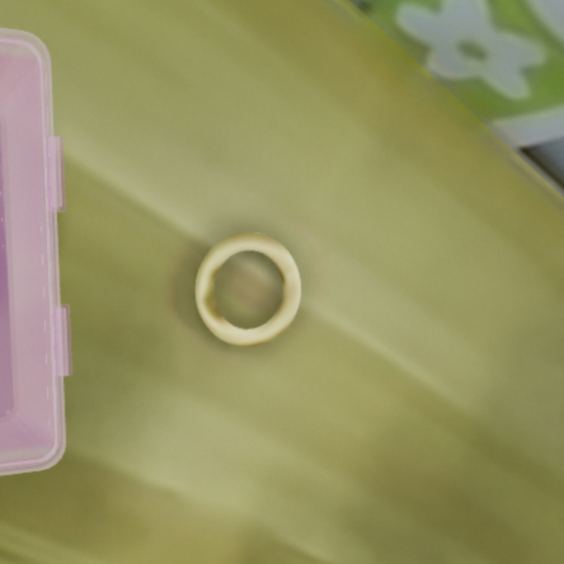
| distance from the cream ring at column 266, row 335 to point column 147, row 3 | 11.3cm. |
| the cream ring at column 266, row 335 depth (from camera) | 25.1cm. |
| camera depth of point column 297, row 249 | 26.5cm. |
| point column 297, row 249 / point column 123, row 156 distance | 7.0cm. |
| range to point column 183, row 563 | 24.3cm. |
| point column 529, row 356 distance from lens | 32.3cm. |
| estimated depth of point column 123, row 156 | 23.3cm. |
